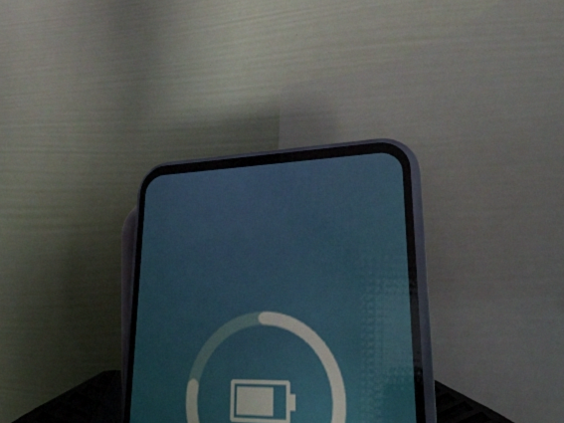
Q1. How far back from the lens is the spot at (222, 35)? No need to be exact.
A1. 23 centimetres

Q2. Work out how much farther the spot at (8, 274) lies from the camera than the spot at (219, 248) does. No need to be exact.
A2. 9 centimetres

Q3. Measure the straight-line distance from the spot at (318, 186) to the spot at (75, 59). No need to be exact.
A3. 17 centimetres

